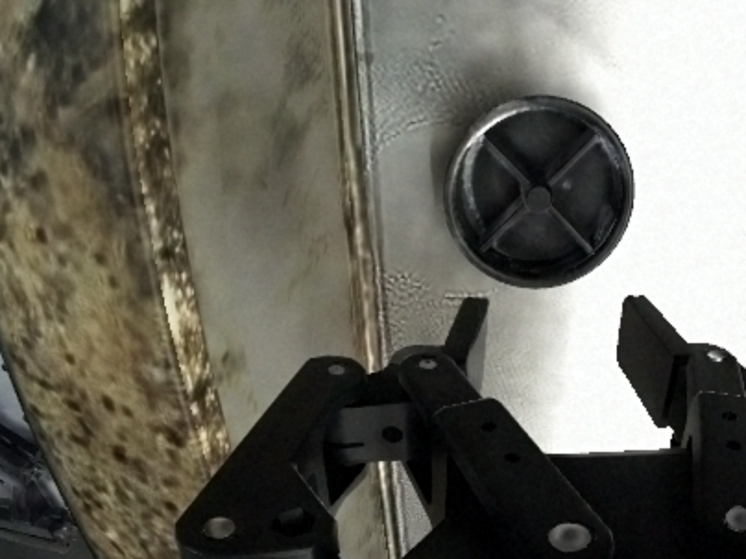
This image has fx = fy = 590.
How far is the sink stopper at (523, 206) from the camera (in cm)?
25.4
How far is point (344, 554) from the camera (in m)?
0.31
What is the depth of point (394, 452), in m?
0.12
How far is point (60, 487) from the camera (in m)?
0.20
